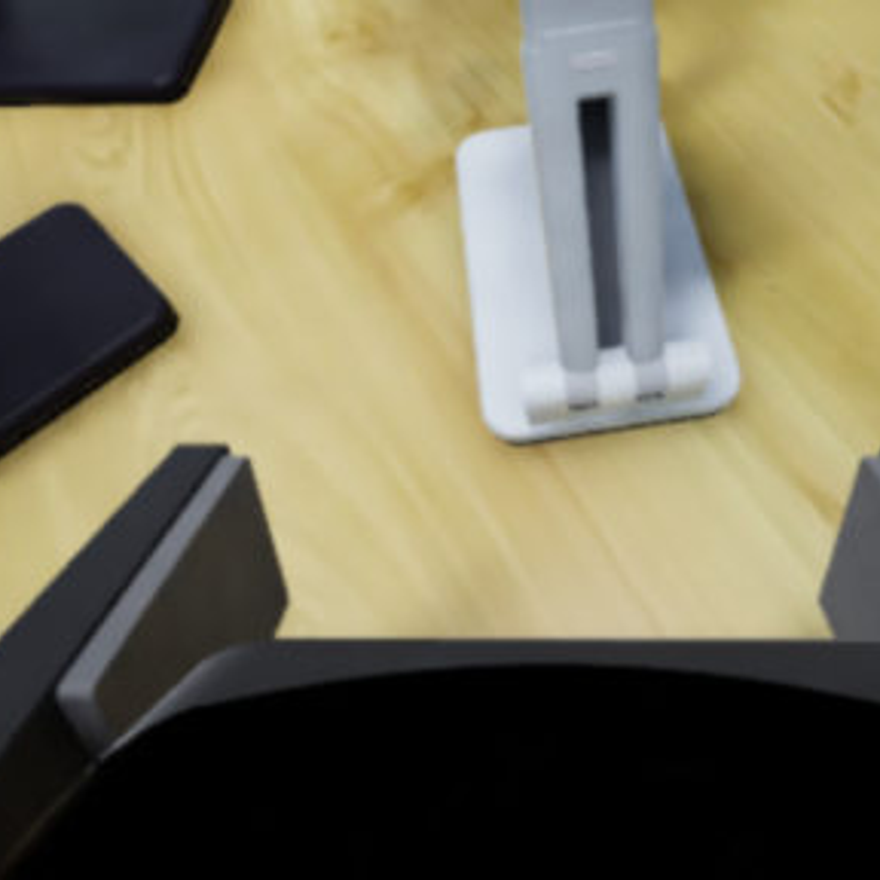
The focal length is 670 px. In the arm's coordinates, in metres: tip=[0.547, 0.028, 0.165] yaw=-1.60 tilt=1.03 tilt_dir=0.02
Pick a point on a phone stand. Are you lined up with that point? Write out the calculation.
Phone stand: at (560, 267)
Spot straight below the gripper: (573, 624)
Gap right in the picture ≈ 0.001 m
Gap up in the picture ≈ 0.063 m
Picture right, in the arm's axes = (cos(yaw), sin(yaw)) = (cos(-1.60), sin(-1.60)) = (-0.029, -1.000)
Picture up, in the arm's axes = (-sin(yaw), cos(yaw)) = (1.000, -0.029)
Move = gap right · picture right + gap up · picture up = 0.001 · (-0.029, -1.000) + 0.063 · (1.000, -0.029) = (0.063, -0.003) m
Target = tip + move = (0.547, 0.028) + (0.063, -0.003) = (0.610, 0.025) m
Length of the move = √(0.063² + (-0.003)²) = 0.063 m
Lined up (within 0.02 m)? 0.063 ≥ 0.02, so no
